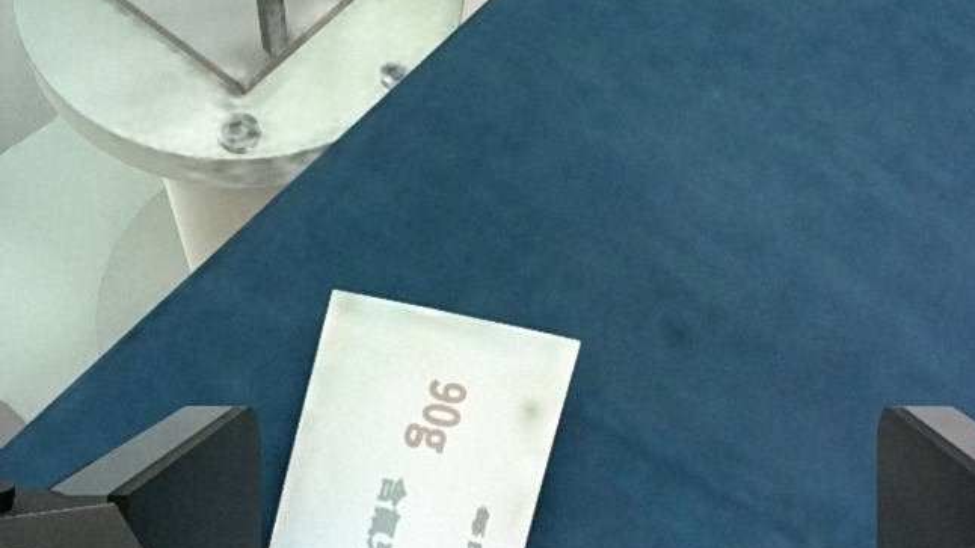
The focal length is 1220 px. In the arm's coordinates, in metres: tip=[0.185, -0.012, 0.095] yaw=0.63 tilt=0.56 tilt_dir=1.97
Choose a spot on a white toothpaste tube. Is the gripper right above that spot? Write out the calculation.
White toothpaste tube: at (444, 452)
Where the gripper would land: below the image
Error right in the image ≈ -0.010 m
Error up in the image ≈ 0.038 m
Image right, in the arm's axes = (cos(yaw), sin(yaw)) = (cos(0.63), sin(0.63)) = (0.808, 0.589)
Image up, in the arm's axes = (-sin(yaw), cos(yaw)) = (-0.589, 0.808)
Move = error right * image right + error up * image up = -0.010 * (0.808, 0.589) + 0.038 * (-0.589, 0.808) = (-0.030, 0.025) m
Target = tip + move = (0.185, -0.012) + (-0.030, 0.025) = (0.155, 0.013) m
Distance to move = sqrt((-0.030)^2 + 0.025^2) = 0.039 m
Lined up (within 0.02 m)? 0.039 >= 0.02, so no
